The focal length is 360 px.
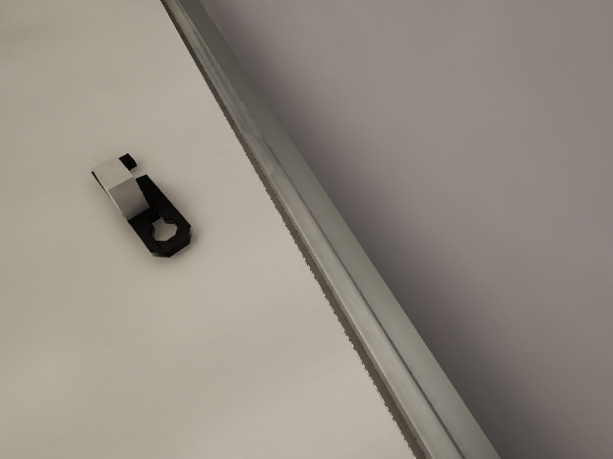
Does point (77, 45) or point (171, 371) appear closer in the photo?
point (171, 371)

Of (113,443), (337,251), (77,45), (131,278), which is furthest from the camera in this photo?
(77,45)

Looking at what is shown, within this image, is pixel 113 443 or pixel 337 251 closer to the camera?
pixel 113 443

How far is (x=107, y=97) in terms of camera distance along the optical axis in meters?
0.172

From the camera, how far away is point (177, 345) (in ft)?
0.369

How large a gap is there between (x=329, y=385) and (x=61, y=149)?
0.479 ft

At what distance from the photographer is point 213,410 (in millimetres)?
104

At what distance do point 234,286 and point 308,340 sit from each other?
30 mm

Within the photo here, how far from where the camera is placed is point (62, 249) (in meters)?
0.127

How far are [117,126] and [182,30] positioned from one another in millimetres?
134

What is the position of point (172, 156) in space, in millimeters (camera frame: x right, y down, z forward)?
(-60, -33, 152)

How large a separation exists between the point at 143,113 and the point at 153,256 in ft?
0.267

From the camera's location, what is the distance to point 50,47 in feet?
0.635

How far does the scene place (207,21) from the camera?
26.2 centimetres

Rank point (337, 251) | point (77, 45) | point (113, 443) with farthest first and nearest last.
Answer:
1. point (77, 45)
2. point (337, 251)
3. point (113, 443)

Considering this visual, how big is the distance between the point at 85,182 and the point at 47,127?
0.044m

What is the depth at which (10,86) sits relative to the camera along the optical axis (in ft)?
0.569

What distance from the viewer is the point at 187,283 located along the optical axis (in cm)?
12.3

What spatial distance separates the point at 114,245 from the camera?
5.08 inches

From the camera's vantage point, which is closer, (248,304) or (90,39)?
(248,304)

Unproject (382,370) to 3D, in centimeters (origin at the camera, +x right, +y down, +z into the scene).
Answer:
(2.5, 4.7, 13.2)

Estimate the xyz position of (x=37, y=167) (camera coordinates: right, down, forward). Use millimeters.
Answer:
(-114, -27, 146)

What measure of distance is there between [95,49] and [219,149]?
4.58 inches
